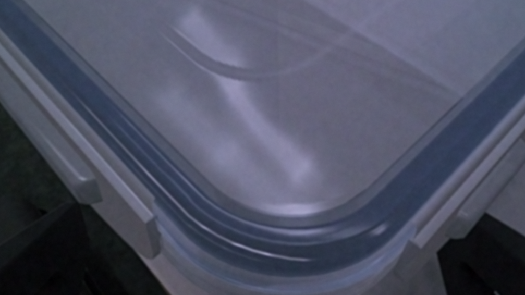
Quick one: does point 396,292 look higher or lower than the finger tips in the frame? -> Lower.
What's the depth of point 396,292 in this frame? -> Approx. 162mm.
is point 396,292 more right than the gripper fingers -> Yes.
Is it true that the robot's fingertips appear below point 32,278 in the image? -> No.
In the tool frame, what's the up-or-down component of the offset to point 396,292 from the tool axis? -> Down 56mm.
